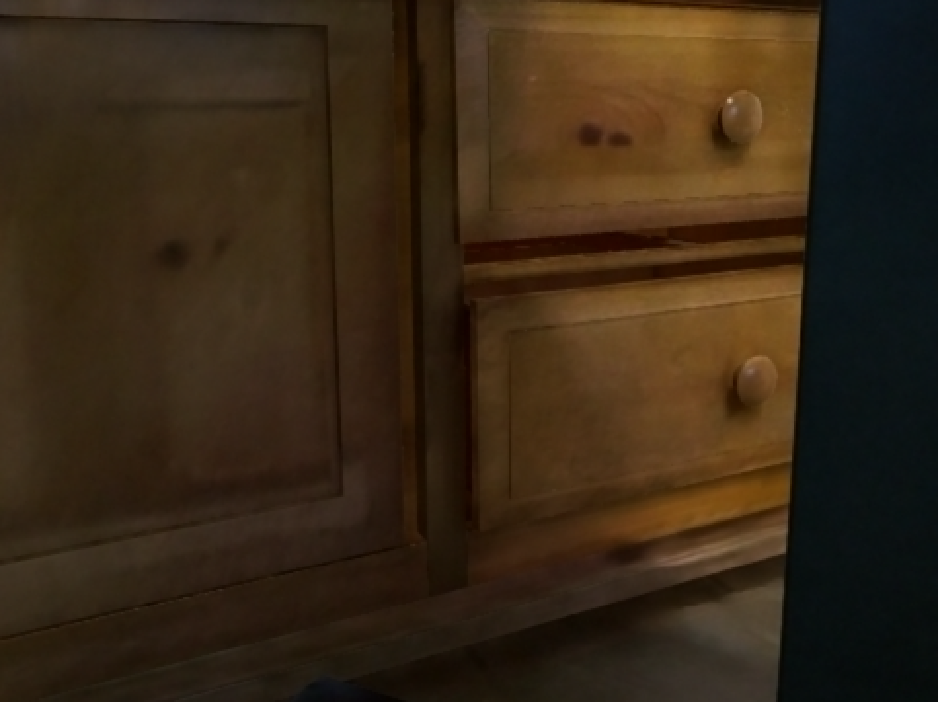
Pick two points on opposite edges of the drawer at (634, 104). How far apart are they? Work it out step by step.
Physical size ≈ 18.7 cm
Edge pixels: (634, 5), (634, 230)
Apparent size = 230 − 5 = 225 px
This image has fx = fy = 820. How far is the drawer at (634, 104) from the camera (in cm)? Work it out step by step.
Distance from the camera = focal length × physical size / apparent size = 820 × 18.7 / 225 = 68.2 cm
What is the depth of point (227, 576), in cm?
61.9
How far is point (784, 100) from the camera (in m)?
0.753
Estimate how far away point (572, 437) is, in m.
0.672
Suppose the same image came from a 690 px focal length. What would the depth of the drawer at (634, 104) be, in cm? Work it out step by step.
Distance from the camera = focal length × physical size / apparent size = 690 × 18.7 / 225 = 57.3 cm
